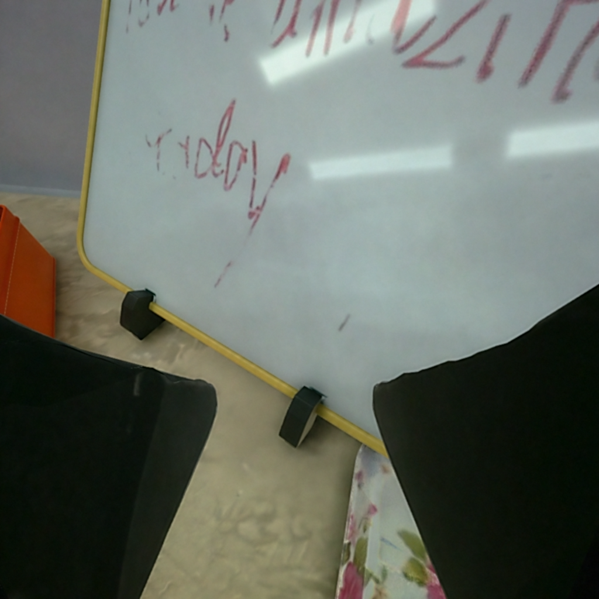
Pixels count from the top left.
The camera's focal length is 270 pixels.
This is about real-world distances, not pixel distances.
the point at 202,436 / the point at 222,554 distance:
4 inches.
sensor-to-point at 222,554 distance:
5 inches.
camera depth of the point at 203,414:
3 inches.
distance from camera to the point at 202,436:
3 inches.
